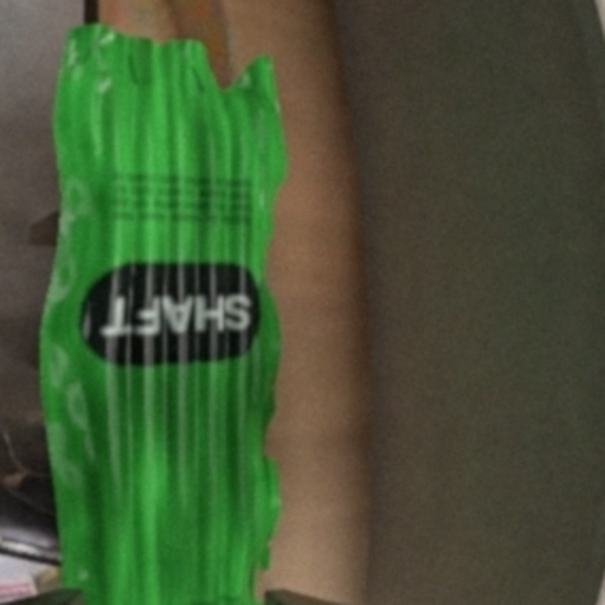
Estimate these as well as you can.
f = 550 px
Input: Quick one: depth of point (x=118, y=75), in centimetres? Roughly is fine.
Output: about 12 centimetres
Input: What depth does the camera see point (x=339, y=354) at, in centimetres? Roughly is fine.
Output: about 16 centimetres
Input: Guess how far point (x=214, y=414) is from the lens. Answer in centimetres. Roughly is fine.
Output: about 13 centimetres
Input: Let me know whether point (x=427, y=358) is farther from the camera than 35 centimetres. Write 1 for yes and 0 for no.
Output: 0
